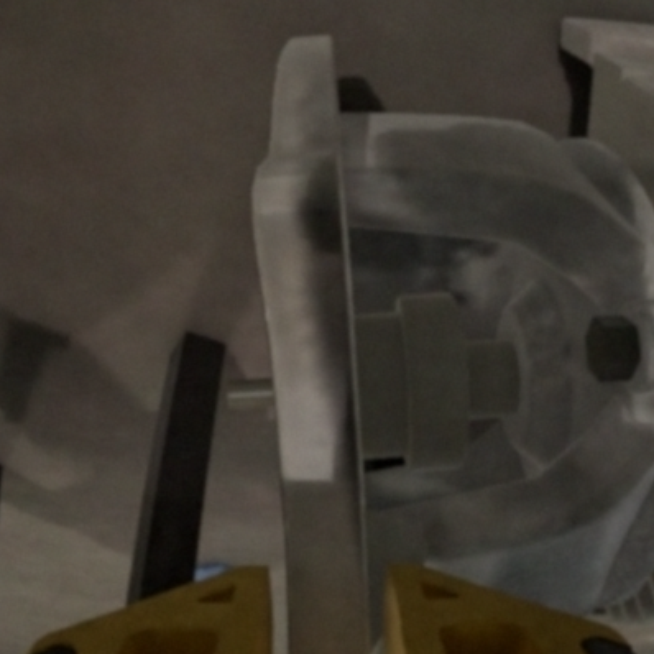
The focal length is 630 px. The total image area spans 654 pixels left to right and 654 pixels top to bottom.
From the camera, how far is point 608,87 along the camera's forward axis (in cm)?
16.4

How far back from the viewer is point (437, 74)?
21.9cm

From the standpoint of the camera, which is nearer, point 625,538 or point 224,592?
point 224,592

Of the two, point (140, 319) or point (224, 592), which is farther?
point (140, 319)

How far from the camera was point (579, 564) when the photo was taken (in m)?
0.13

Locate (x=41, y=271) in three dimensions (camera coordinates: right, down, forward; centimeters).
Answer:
(-14.3, -3.0, 29.8)

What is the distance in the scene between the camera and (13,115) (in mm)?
226

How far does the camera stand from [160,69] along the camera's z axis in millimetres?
216

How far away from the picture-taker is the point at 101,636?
6.2 centimetres

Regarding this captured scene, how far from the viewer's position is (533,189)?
12.9 cm

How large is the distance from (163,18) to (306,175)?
0.512 ft

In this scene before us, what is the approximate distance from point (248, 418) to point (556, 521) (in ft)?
1.01

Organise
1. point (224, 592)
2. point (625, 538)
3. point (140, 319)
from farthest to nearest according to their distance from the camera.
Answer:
point (140, 319)
point (625, 538)
point (224, 592)

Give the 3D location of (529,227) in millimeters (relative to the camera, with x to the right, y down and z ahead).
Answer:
(44, -22, 134)

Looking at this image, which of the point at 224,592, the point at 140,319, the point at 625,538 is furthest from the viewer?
the point at 140,319

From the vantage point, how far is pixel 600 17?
195mm

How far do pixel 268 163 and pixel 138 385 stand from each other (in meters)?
0.32

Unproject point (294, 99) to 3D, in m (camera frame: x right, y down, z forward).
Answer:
(-0.006, -0.043, 0.114)

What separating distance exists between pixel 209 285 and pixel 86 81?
0.12 m

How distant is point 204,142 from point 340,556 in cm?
19.3

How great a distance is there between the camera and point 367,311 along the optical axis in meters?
0.26

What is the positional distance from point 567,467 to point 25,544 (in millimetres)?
681
